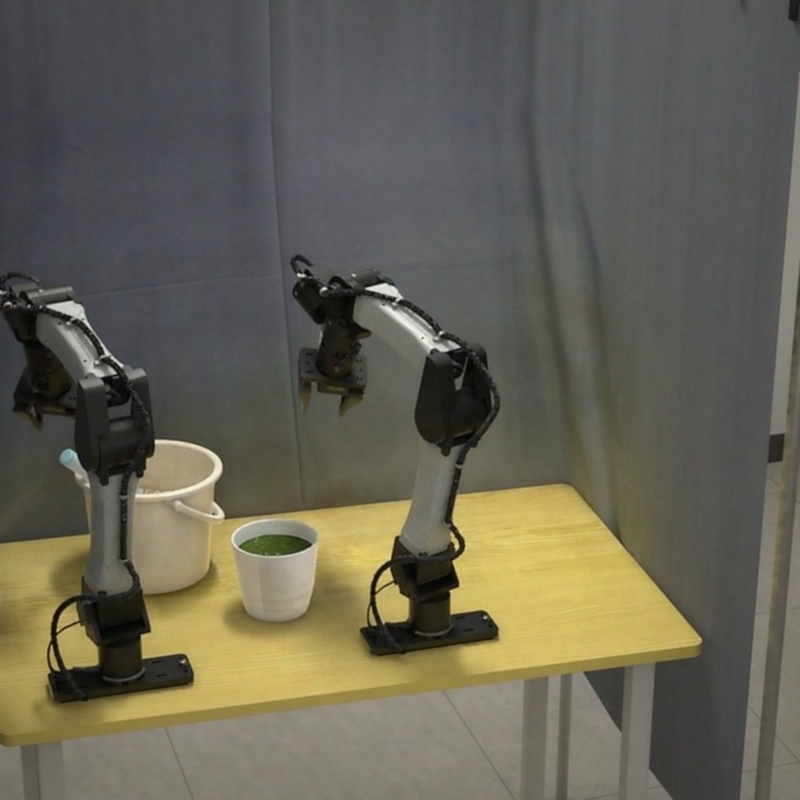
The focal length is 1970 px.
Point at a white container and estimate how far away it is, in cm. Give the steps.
Location: (283, 587)
Edges: (275, 518), (275, 621)
Span in pixels = 621 - 518 = 103 px
Actual span ~ 16.3 cm
Distance from the camera = focal length * actual span / span in pixels = 1970 * 16.3 / 103 = 311.8 cm
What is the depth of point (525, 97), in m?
3.162
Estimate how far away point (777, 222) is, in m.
2.564
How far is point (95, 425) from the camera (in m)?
2.575
